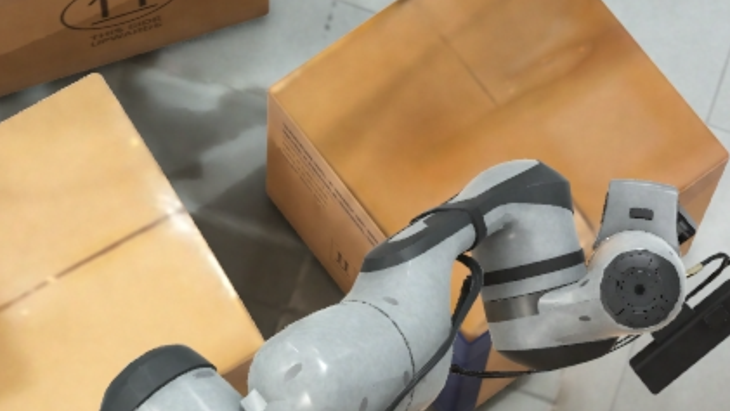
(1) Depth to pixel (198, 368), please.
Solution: Roughly 2.46 m.
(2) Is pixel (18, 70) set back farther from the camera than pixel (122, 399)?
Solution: Yes.
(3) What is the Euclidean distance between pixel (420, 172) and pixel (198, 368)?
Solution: About 0.63 m.
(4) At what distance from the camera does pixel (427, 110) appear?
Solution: The camera is 3.06 m from pixel (427, 110).
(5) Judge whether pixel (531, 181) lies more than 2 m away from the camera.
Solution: Yes.
